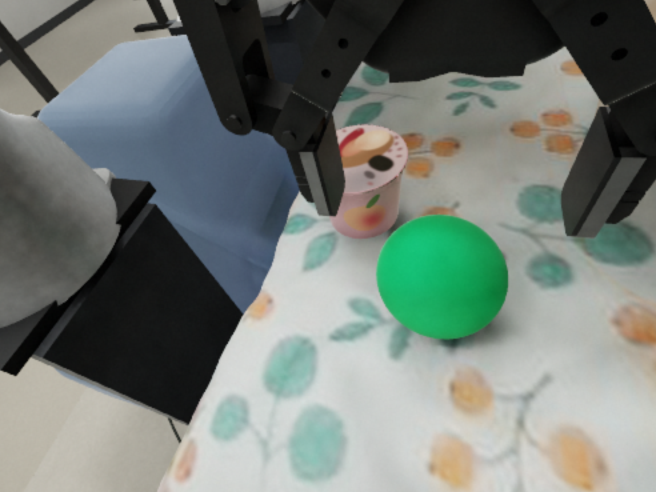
[INFO] Euclidean distance the green round ball near (427,270) to the surface at (326,423): 0.09 m
[INFO] distance from camera to the green round ball near (427,270): 0.16 m
[INFO] the surface at (343,400) distance from lens: 0.19 m
[INFO] camera-to-surface at (326,423) distance: 0.18 m
[INFO] straight-line distance the surface at (590,43) to the surface at (334,302): 0.17 m
[INFO] the surface at (616,371) camera range: 0.18 m
[INFO] camera range to the surface at (334,302): 0.22 m
[INFO] the surface at (182,360) distance from viewpoint: 0.37 m
